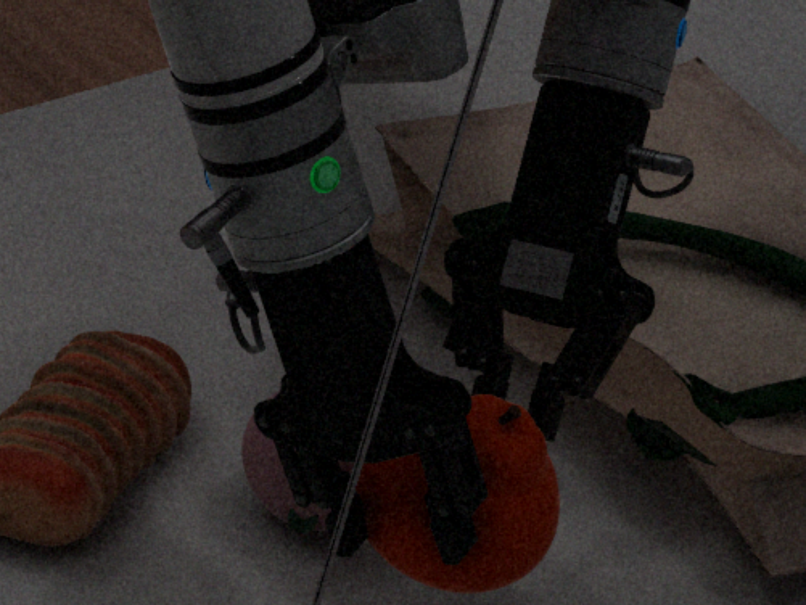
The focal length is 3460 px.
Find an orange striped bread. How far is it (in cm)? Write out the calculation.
Location: (95, 390)
Edges: (25, 392), (125, 485)
Size in pixels = sqrt((125 - 25)^2 + (485 - 392)^2) = 137 px
Real size: about 6.2 cm
Distance = focal length * real size / size in pixels = 3460 * 6.2 / 137 = 156.6 cm
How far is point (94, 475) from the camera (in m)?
1.464
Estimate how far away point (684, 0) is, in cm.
145.5
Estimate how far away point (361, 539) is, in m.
1.427
